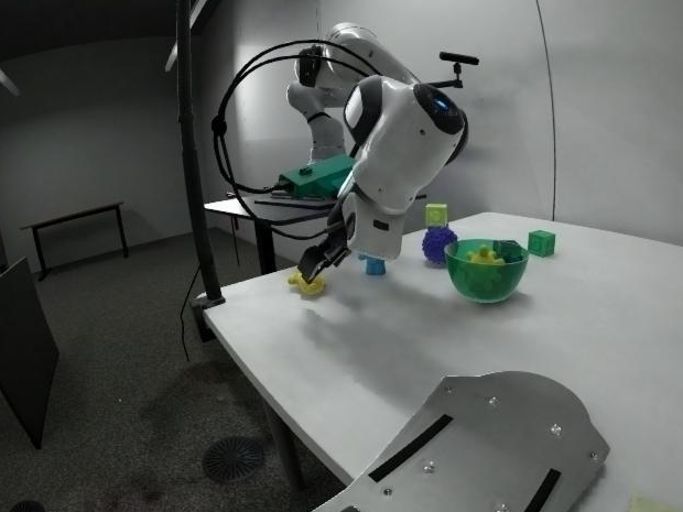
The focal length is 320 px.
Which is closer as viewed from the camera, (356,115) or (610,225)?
(356,115)

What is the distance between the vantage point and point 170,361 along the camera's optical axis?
1423mm

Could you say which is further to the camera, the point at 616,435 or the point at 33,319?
the point at 33,319

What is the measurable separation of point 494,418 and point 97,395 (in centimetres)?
163.1

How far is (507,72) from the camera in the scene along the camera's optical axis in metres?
1.037

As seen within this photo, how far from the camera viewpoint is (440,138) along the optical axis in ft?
0.959

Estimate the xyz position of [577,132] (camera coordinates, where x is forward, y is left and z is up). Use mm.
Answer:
(893, -866, 452)

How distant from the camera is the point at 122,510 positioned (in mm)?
596

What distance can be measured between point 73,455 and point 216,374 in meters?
0.767

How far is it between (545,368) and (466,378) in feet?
0.385

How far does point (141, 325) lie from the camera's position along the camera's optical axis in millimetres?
1801

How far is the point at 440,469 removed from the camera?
7.83 inches

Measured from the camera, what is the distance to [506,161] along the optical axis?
1.173 m

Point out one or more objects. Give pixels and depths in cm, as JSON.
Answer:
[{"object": "green cube", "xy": [539, 239], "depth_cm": 69.0}, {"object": "green bowl", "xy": [472, 276], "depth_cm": 46.4}]

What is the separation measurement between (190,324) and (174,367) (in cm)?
47.2

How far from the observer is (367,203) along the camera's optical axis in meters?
0.371

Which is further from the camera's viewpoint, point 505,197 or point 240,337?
point 505,197

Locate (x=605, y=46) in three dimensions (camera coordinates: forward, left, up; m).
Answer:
(0.683, -0.931, 0.739)
